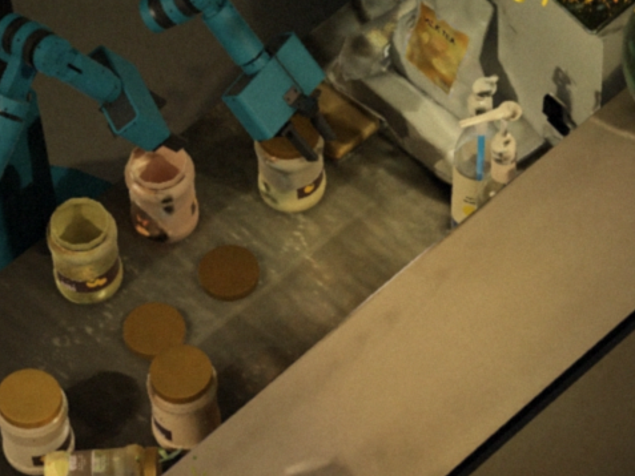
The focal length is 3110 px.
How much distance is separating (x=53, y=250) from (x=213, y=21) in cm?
40.7

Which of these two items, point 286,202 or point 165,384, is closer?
point 165,384

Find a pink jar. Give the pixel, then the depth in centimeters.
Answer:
(161, 200), 454.3 centimeters

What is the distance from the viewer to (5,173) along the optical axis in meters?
4.913

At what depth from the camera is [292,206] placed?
465.1 centimetres

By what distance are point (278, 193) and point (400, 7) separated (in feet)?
1.223

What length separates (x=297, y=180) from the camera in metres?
4.599

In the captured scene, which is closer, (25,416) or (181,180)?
(25,416)

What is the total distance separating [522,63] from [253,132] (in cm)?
42.2

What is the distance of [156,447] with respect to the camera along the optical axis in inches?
171.71

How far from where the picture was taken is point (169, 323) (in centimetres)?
455.1

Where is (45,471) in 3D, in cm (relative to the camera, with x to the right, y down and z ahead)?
(-37.7, 32.5, 432.6)

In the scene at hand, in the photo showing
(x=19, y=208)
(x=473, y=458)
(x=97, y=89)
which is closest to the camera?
(x=473, y=458)

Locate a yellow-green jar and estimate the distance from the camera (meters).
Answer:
(80, 274), 4.523 meters

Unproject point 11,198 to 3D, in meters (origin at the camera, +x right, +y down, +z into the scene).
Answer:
(-0.489, -0.063, 4.972)

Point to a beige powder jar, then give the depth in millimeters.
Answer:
[281,184], 4609 millimeters

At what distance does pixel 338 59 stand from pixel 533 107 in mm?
333

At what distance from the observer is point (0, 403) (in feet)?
14.215

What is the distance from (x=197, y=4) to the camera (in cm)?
441.5

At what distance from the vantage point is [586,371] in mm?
4169

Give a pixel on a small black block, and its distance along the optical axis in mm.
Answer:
(554, 112), 4569 mm
